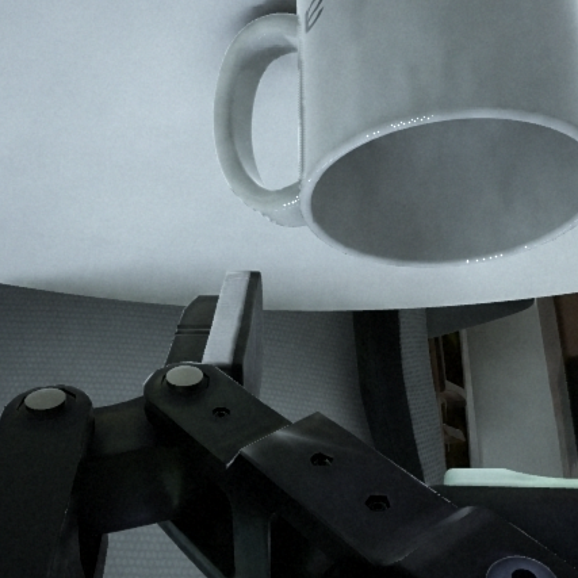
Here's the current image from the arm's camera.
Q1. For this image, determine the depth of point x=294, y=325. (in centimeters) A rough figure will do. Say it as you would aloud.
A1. sixty-one centimetres

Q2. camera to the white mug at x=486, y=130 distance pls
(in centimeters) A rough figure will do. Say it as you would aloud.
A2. twenty-six centimetres

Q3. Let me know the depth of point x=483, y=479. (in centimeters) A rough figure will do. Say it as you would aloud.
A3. ten centimetres

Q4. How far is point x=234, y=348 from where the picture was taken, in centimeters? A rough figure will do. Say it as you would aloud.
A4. thirteen centimetres

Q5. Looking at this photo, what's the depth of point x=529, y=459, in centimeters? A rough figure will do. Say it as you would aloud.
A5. one hundred forty-eight centimetres

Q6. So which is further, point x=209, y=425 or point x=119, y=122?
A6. point x=119, y=122

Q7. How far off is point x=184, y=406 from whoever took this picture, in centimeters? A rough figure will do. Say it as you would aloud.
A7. eleven centimetres

